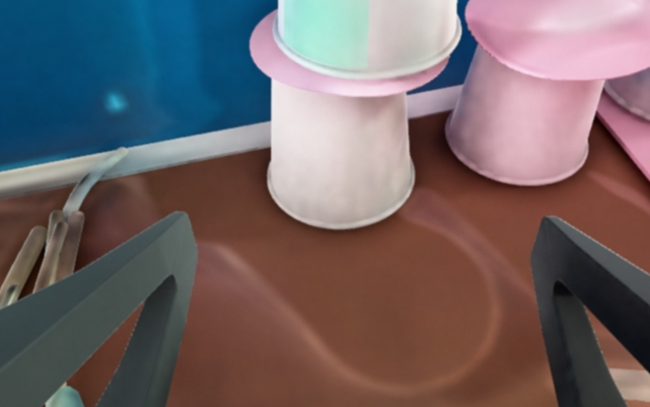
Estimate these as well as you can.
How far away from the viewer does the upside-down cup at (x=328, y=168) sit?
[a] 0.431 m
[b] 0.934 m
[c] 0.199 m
[c]
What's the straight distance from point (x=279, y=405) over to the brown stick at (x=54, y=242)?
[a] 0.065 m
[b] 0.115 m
[b]
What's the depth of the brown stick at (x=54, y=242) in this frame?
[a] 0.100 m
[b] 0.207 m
[b]
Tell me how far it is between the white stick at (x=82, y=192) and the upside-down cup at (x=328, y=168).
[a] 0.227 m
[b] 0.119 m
[b]
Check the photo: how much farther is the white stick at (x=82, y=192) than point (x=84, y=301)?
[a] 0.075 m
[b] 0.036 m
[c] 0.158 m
[c]
